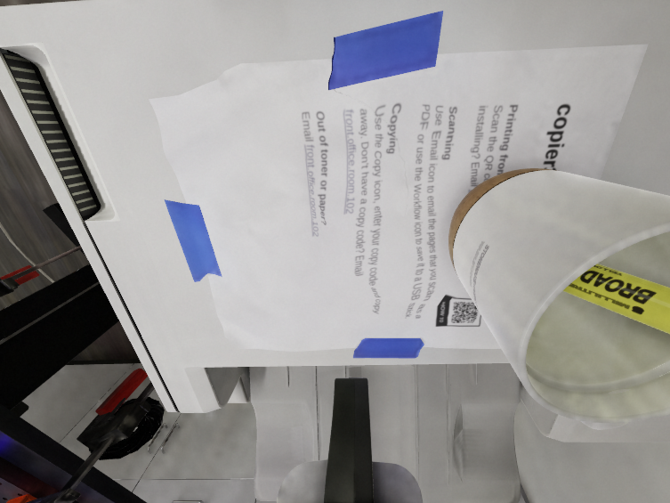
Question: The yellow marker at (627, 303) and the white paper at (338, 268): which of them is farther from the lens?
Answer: That would be the white paper.

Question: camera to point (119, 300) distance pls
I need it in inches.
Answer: 9.8 in.

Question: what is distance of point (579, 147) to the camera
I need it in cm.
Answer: I'd say 16.1 cm.

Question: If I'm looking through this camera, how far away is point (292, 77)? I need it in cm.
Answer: Close to 16.5 cm.

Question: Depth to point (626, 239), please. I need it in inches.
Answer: Depth: 2.8 in.

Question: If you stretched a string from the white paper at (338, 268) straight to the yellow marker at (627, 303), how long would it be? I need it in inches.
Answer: My estimate is 6.3 in.

